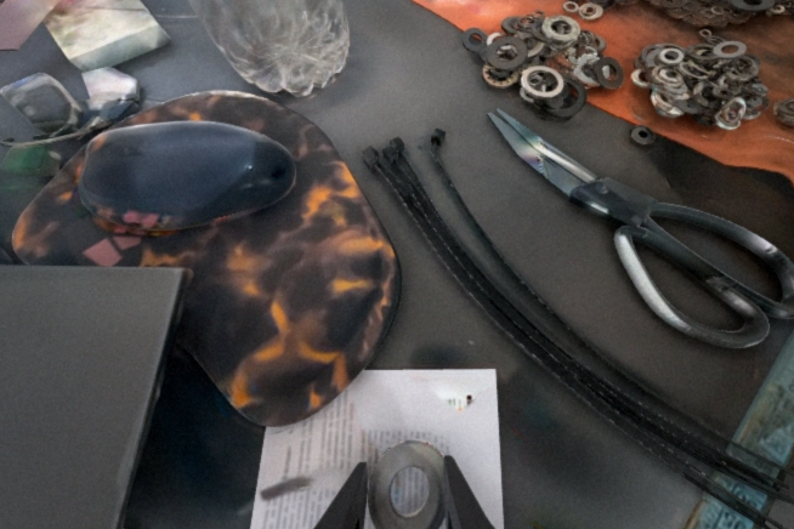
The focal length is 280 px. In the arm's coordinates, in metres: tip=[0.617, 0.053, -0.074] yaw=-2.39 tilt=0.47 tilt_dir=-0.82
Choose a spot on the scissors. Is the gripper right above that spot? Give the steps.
Scissors: at (606, 198)
Spot straight below the gripper: (407, 452)
Offset right in the image ~ 0.111 m
Offset up in the image ~ 0.122 m
Image right, in the arm's axes = (cos(yaw), sin(yaw)) = (cos(-2.39), sin(-2.39)) = (-0.731, -0.683)
Image up, in the arm's axes = (-sin(yaw), cos(yaw)) = (0.683, -0.731)
Move = offset right * image right + offset up * image up = 0.111 * (-0.731, -0.683) + 0.122 * (0.683, -0.731) = (0.002, -0.165) m
Goal = tip + move = (0.617, 0.053) + (0.002, -0.165) = (0.619, -0.112) m
Distance to move = sqrt(0.002**2 + (-0.165)**2) = 0.165 m
Lined up (within 0.02 m)? 0.165 >= 0.02, so no
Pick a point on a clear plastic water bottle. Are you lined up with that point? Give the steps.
Clear plastic water bottle: at (274, 0)
Spot straight below the gripper: (407, 452)
Offset right in the image ~ -0.065 m
Offset up in the image ~ 0.200 m
Image right, in the arm's axes = (cos(yaw), sin(yaw)) = (cos(-2.39), sin(-2.39)) = (-0.731, -0.683)
Image up, in the arm's axes = (-sin(yaw), cos(yaw)) = (0.683, -0.731)
Move = offset right * image right + offset up * image up = -0.065 * (-0.731, -0.683) + 0.200 * (0.683, -0.731) = (0.184, -0.102) m
Goal = tip + move = (0.617, 0.053) + (0.184, -0.102) = (0.801, -0.049) m
Distance to move = sqrt(0.184**2 + (-0.102)**2) = 0.210 m
Lined up (within 0.02 m)? 0.210 >= 0.02, so no
